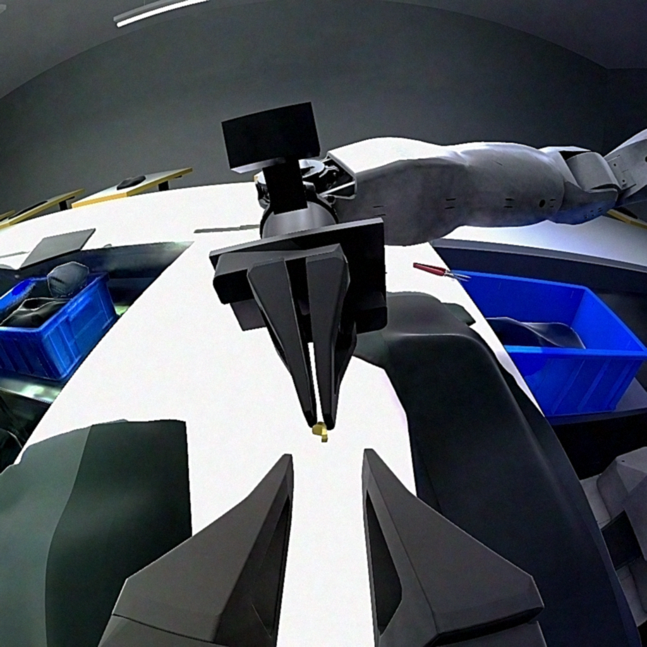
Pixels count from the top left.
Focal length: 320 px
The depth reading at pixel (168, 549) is 0.167 metres.
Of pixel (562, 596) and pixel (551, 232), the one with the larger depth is pixel (551, 232).
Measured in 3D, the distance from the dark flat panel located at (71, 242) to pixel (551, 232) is 1.814 metres.
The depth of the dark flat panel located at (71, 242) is 0.911 metres.
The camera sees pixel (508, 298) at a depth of 0.794 metres.
